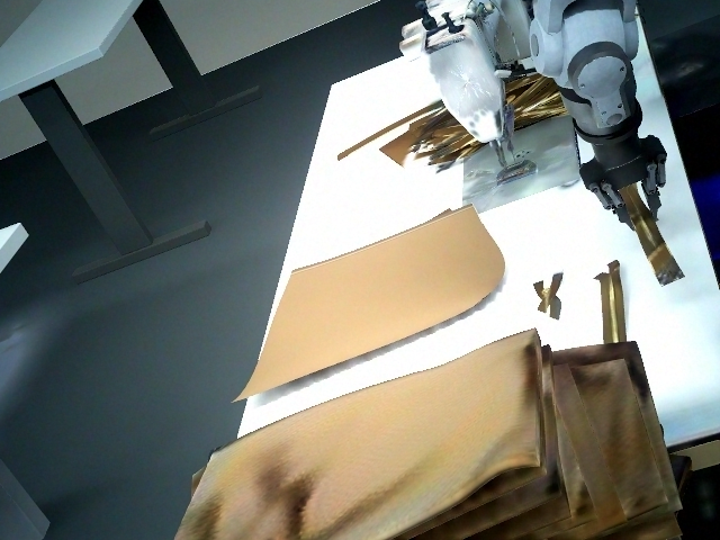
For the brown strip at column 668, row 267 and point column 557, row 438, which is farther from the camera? brown strip at column 668, row 267
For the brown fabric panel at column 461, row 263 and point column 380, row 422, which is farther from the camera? brown fabric panel at column 461, row 263
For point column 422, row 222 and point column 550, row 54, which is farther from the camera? point column 422, row 222
